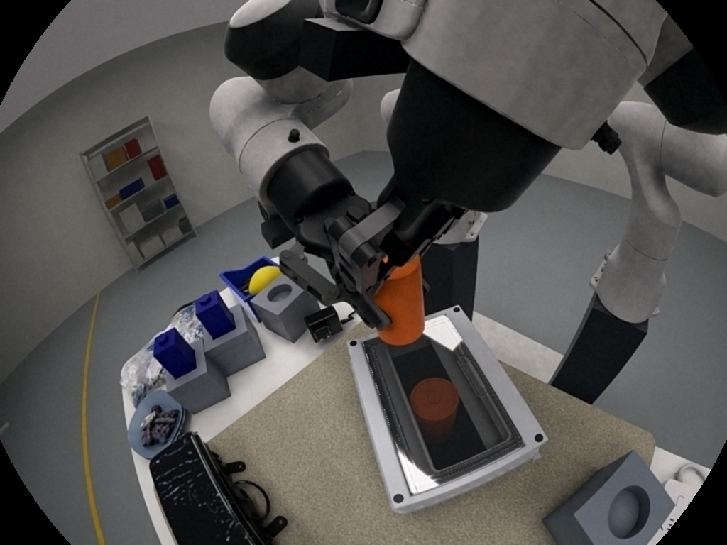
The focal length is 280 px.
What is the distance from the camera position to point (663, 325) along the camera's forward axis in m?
0.897

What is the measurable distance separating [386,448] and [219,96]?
1.346 ft

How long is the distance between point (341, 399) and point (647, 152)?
0.603 m

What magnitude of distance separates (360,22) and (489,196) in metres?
0.091

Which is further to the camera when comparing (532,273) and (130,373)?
(532,273)

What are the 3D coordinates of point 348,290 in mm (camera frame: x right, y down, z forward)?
(-12, 15, 224)

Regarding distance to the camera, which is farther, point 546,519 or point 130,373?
point 130,373

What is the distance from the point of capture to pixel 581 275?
4.577 ft

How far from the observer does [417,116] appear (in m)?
0.090

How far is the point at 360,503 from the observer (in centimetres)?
23.0

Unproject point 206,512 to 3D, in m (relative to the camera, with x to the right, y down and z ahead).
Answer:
(-0.166, 0.255, 0.179)

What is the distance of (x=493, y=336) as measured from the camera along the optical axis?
1.177 meters

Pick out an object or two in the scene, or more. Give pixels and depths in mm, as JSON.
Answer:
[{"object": "grey block", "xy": [564, 509], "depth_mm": 143}, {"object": "blue block", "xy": [212, 319], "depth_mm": 423}, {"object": "glossy black box", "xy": [194, 472], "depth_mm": 218}, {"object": "grey box", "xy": [419, 428], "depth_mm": 210}]

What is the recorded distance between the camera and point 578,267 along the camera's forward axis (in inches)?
57.27

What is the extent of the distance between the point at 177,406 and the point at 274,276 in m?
0.346

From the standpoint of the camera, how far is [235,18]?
148mm

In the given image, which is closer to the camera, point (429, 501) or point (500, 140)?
point (500, 140)

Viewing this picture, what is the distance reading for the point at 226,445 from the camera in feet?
0.998
